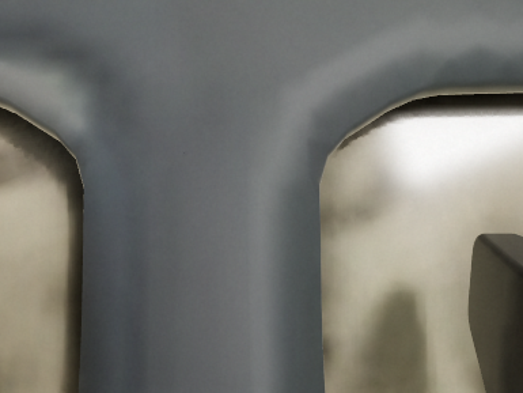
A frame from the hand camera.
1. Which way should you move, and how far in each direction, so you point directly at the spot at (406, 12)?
right 27 millimetres / up 26 millimetres
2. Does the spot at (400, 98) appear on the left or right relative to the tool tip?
right
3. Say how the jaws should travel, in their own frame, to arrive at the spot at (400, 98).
right 26 millimetres / up 16 millimetres / forward 16 millimetres
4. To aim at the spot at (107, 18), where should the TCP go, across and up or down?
left 8 millimetres / up 26 millimetres
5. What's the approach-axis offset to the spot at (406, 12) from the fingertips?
19 millimetres
